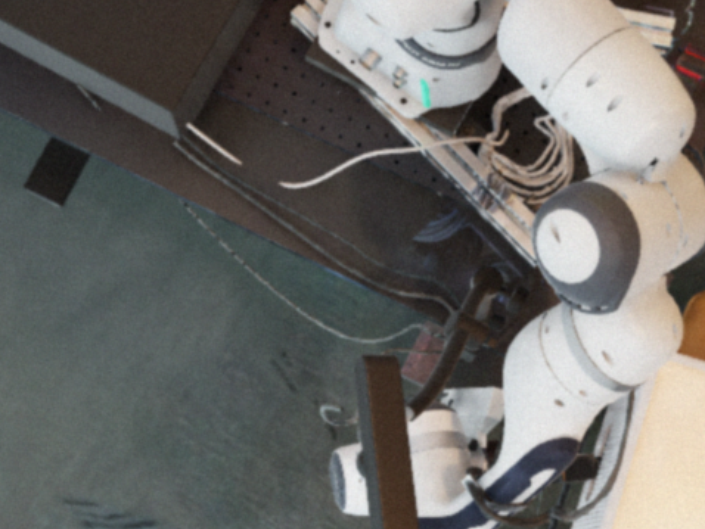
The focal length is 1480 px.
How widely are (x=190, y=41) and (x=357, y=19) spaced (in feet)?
0.649

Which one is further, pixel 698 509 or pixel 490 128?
pixel 490 128

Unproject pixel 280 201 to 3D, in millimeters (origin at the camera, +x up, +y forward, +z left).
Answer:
(78, 1834, 88)

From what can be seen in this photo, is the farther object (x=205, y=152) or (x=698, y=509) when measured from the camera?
(x=205, y=152)

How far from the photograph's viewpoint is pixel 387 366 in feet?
4.092

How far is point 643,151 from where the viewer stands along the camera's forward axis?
53.45 inches

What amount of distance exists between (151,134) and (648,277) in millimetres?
720

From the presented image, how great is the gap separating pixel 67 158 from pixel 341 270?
855 millimetres

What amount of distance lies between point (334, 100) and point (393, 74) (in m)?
0.136

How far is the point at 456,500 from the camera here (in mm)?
1578

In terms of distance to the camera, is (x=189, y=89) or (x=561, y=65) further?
(x=189, y=89)

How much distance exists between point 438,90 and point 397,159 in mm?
129

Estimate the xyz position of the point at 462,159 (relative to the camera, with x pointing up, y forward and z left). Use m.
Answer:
(0.126, 1.808, -0.132)

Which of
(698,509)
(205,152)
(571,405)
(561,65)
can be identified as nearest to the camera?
(561,65)

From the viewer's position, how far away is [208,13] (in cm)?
175.9

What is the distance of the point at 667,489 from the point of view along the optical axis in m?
1.708

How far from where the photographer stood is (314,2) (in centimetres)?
183.6

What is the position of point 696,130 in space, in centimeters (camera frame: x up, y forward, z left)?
(16.4, 185.6, -42.1)

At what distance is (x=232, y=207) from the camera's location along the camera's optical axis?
183.2 centimetres

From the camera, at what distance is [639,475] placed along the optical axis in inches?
67.40

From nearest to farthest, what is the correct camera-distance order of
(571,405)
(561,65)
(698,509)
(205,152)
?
(561,65), (571,405), (698,509), (205,152)

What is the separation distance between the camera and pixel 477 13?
1.543 metres

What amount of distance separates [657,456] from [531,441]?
28.4 cm
